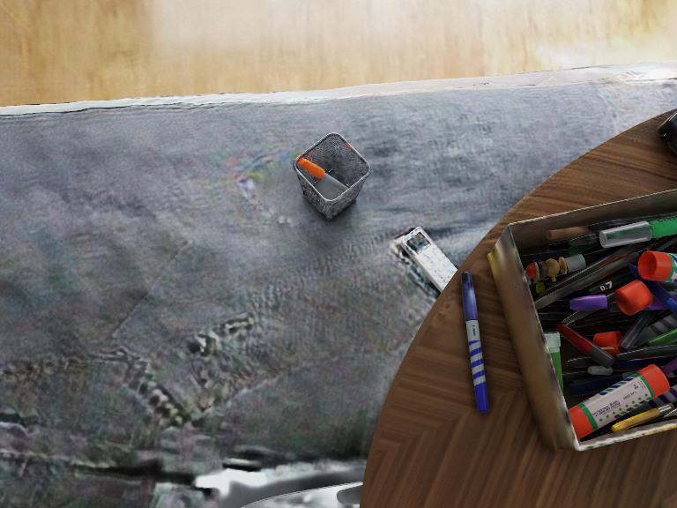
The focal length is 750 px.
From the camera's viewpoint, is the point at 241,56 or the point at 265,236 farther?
the point at 241,56

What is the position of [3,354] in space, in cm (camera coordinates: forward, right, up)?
(122.6, -54.9, -16.4)

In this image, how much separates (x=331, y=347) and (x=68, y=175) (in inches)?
21.52

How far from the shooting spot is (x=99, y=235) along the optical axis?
1.267 metres

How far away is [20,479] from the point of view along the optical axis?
1177 millimetres

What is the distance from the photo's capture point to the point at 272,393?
1.198 meters

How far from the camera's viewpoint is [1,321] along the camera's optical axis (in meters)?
1.239

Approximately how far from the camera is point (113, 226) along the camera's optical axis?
127.1cm

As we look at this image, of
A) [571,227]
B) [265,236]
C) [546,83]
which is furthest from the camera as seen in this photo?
[546,83]

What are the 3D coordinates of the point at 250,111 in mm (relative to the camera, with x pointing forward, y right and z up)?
(1379, -161, 262)

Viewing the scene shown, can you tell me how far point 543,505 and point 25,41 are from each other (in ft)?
5.610

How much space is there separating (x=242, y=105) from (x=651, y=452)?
956mm

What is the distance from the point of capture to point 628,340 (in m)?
0.683

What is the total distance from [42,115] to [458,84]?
77.8cm

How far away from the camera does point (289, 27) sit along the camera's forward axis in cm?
188.1

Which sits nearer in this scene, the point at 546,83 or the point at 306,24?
the point at 546,83

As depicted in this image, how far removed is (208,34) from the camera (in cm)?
187.7
